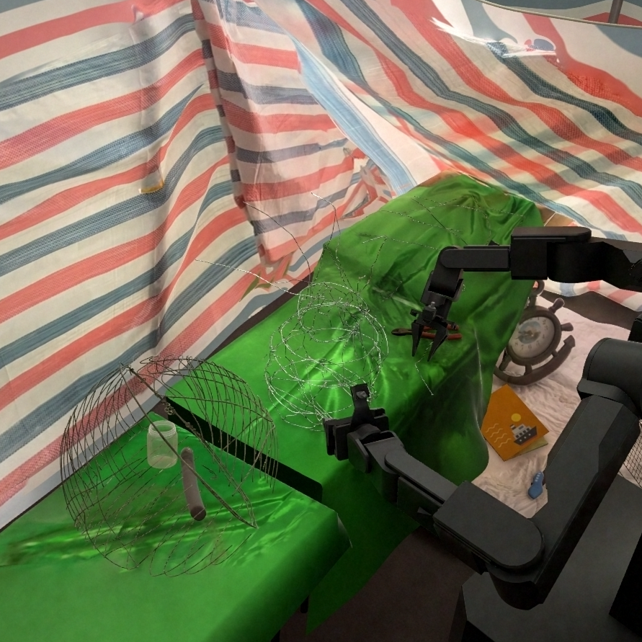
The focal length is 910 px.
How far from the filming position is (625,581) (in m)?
1.86

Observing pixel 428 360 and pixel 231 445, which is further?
pixel 428 360

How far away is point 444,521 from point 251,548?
1.398 ft

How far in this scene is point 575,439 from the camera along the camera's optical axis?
54.52 inches

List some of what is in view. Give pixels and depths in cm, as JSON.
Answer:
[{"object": "orange picture card", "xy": [506, 411], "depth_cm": 262.7}, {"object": "ship wheel clock", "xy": [532, 336], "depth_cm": 274.5}]

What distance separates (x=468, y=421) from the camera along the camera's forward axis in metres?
2.20

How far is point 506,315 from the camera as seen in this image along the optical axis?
2.36 meters

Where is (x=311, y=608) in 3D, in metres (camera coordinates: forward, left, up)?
(1.770, 0.018, -0.556)

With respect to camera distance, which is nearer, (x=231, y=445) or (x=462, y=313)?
(x=231, y=445)

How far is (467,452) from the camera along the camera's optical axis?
2207mm

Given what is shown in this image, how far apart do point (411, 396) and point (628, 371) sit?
627 mm

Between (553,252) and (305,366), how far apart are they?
0.59 m

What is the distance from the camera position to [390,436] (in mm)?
1574

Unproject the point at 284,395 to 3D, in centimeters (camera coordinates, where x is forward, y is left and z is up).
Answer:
(194.3, 7.7, -15.8)

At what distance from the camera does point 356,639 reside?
2.13 m

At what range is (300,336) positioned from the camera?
2108mm

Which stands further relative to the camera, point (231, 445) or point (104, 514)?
point (231, 445)

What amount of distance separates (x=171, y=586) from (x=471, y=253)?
3.113 ft
